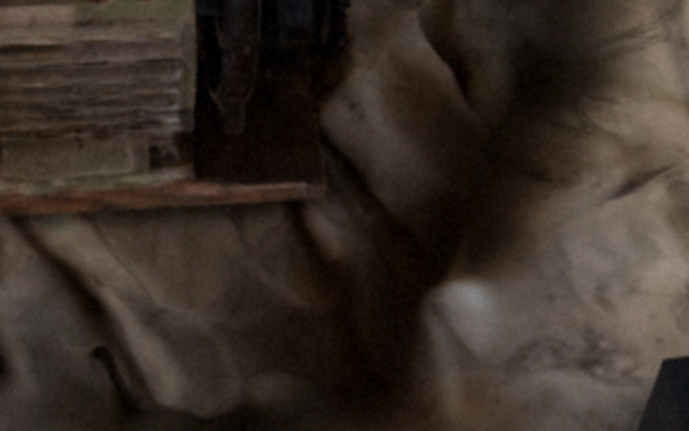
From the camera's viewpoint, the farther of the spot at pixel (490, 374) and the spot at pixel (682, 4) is the spot at pixel (682, 4).
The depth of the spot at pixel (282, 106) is 36.0 inches.
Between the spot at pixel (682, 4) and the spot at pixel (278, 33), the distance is 9.7 inches.
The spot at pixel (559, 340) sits 33.0 inches from the camera.
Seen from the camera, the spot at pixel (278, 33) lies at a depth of 33.0 inches.
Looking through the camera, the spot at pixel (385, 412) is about 32.2 inches away.
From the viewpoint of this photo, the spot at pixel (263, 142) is 35.4 inches away.
